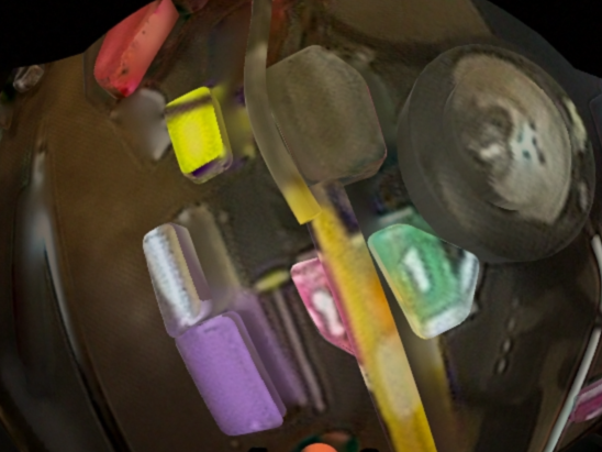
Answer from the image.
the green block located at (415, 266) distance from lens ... 8 centimetres
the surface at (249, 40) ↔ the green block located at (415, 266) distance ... 8 centimetres
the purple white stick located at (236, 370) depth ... 8 centimetres
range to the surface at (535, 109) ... 7 centimetres
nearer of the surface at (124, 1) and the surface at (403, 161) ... the surface at (124, 1)
